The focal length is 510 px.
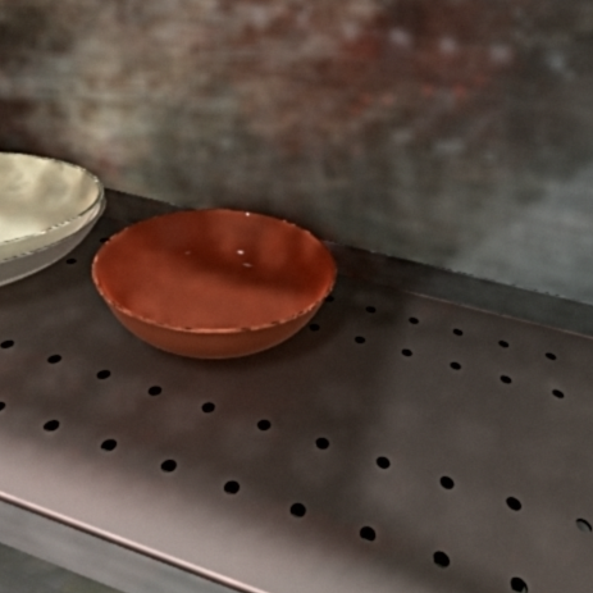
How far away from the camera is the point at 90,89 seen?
465 millimetres

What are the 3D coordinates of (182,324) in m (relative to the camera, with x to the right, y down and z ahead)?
(-0.079, 0.012, 0.388)

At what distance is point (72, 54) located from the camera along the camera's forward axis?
0.45m

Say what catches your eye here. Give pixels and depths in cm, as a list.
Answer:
- red bowl [188, 276]: 43.5 cm

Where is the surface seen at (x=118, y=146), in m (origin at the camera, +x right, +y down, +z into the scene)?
(-0.168, -0.151, 0.488)

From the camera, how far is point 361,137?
405 millimetres

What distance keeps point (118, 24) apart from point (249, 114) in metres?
0.14

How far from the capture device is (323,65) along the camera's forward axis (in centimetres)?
38.4

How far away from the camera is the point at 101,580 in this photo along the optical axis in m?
0.29

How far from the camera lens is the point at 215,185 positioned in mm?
475

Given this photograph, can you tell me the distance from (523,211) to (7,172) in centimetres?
46.9

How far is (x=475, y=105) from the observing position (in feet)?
1.19

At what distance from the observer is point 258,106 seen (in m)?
0.42
